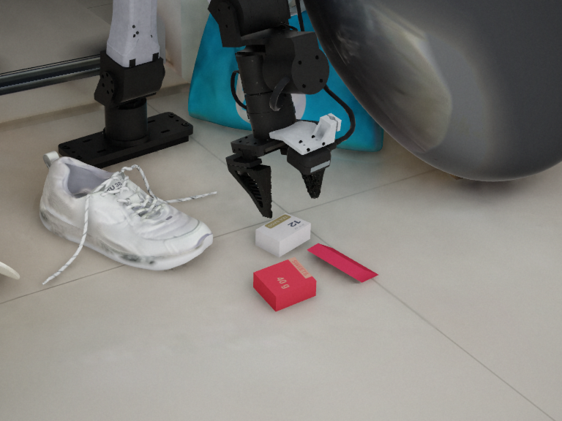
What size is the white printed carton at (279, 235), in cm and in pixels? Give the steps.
Actual size: about 6.9 cm
Edges: (260, 247), (305, 220)
Size in the image = sqrt((305 - 260)^2 + (247 - 220)^2) = 52 px
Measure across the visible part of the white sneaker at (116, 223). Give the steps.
Actual size: about 10.4 cm
Edges: (103, 254), (134, 183)
Size in the image = sqrt((134 - 103)^2 + (254 - 183)^2) = 77 px
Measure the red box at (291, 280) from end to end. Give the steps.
Actual size: about 6.7 cm
Edges: (259, 294), (310, 273)
Size in the image = sqrt((310 - 259)^2 + (294 - 273)^2) = 55 px
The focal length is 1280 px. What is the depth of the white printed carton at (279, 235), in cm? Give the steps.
Distance from the camera = focal length * actual size / size in the image = 1280 * 6.9 / 52 = 169.8 cm
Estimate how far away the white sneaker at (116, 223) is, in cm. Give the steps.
Distance from the camera = focal length * actual size / size in the image = 1280 * 10.4 / 77 = 172.9 cm
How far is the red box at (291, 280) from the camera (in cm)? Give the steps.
Distance from the camera = focal length * actual size / size in the image = 1280 * 6.7 / 55 = 155.9 cm
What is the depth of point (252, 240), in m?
1.697
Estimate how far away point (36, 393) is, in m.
1.406
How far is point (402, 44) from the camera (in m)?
1.616
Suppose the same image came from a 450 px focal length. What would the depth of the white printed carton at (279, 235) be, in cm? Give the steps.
Distance from the camera = focal length * actual size / size in the image = 450 * 6.9 / 52 = 59.7 cm
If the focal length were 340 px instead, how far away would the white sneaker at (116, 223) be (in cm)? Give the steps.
Distance from the camera = focal length * actual size / size in the image = 340 * 10.4 / 77 = 45.9 cm
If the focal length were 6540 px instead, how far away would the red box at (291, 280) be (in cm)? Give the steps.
Distance from the camera = focal length * actual size / size in the image = 6540 * 6.7 / 55 = 796.7 cm
